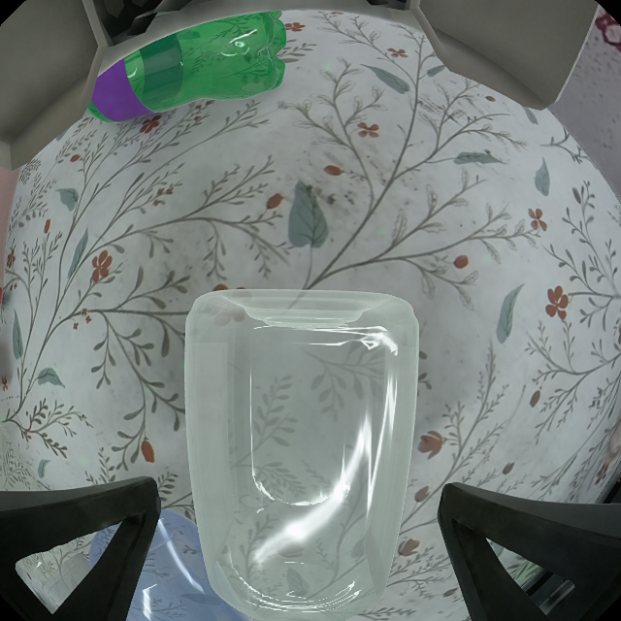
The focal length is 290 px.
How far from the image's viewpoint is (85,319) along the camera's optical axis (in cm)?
11.7

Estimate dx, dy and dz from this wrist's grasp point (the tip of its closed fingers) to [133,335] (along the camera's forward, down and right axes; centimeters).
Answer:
(4.3, -5.0, -7.8)

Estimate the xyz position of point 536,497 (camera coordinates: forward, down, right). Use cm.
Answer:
(10.1, 10.2, 12.3)

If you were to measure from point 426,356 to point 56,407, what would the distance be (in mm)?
193

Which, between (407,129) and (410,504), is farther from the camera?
(407,129)

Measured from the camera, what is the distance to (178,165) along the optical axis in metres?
0.13

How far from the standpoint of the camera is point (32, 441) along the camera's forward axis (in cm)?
10.9

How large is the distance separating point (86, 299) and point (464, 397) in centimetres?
18.7

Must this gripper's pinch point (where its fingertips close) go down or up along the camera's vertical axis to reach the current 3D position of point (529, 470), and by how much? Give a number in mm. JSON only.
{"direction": "down", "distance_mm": 20}

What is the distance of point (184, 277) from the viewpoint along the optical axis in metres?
0.12

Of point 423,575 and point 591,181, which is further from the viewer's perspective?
point 591,181

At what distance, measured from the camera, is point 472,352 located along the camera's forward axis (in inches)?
4.39

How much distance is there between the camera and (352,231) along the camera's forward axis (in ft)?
0.39

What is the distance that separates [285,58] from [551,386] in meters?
0.24

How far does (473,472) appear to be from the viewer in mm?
105

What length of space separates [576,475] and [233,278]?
223 mm

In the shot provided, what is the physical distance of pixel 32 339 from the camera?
0.384 ft

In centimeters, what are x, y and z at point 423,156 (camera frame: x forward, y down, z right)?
(12.3, -7.7, 5.6)

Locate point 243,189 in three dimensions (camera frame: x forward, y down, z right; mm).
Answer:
(123, -55, -31)

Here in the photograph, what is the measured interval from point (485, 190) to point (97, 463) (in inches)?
9.68

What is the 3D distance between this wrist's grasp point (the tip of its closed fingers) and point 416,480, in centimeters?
6.0

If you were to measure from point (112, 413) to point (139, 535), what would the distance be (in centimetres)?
7.3

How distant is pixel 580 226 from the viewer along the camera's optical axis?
0.386 ft

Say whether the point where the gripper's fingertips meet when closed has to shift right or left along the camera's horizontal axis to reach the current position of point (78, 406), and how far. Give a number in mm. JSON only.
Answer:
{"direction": "left", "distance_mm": 119}
